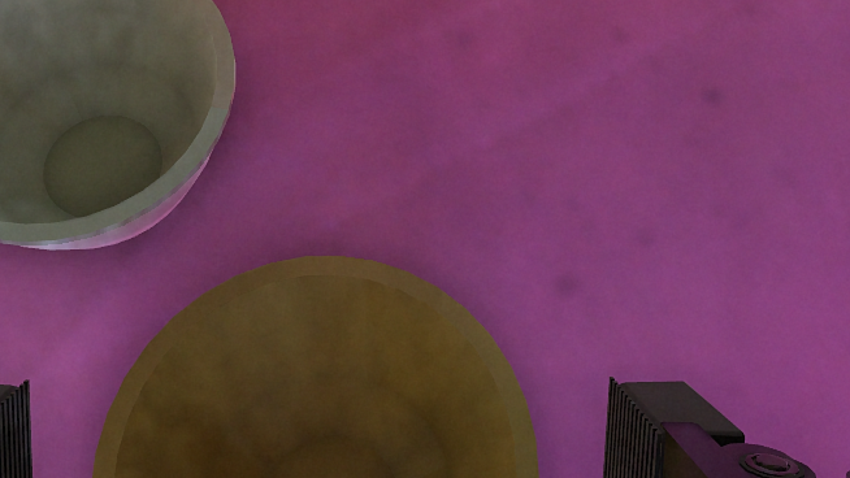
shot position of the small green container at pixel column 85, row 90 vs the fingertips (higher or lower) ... Higher.
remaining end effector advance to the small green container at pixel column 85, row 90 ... 3.0 inches.
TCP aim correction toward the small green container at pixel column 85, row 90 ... Left by 2.0 inches, up by 1.7 inches.
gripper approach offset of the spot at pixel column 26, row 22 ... 2.6 inches.
